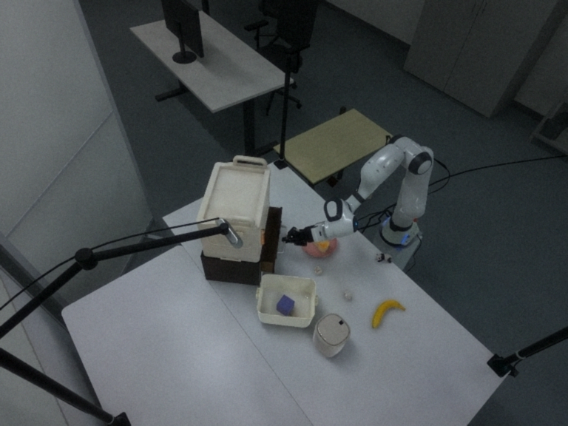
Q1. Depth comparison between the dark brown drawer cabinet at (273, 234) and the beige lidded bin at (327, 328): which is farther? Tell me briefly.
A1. The dark brown drawer cabinet, it's more distant.

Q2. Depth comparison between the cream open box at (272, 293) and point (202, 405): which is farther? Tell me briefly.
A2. The cream open box at (272, 293), it's more distant.

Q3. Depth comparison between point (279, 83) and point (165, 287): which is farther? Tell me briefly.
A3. Point (279, 83), it's more distant.

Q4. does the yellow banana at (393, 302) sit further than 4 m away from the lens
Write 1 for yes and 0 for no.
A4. 0

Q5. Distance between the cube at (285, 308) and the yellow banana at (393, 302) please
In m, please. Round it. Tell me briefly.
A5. About 0.5 m, straight-line.

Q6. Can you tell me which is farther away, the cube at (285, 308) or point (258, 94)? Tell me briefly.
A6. That would be point (258, 94).

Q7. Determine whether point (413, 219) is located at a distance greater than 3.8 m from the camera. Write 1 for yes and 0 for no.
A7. 0

